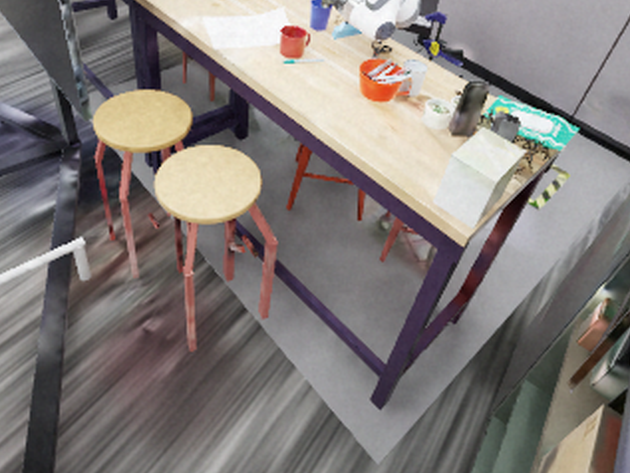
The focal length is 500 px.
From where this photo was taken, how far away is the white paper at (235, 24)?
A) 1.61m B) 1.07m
A) 1.61m
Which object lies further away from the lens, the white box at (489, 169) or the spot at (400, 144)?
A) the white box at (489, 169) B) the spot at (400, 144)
B) the spot at (400, 144)
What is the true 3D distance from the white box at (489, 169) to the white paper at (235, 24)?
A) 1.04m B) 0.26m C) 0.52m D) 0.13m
A) 1.04m
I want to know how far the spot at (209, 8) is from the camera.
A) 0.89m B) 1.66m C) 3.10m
B) 1.66m
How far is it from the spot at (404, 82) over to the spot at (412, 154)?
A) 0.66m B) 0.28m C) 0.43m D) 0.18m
B) 0.28m
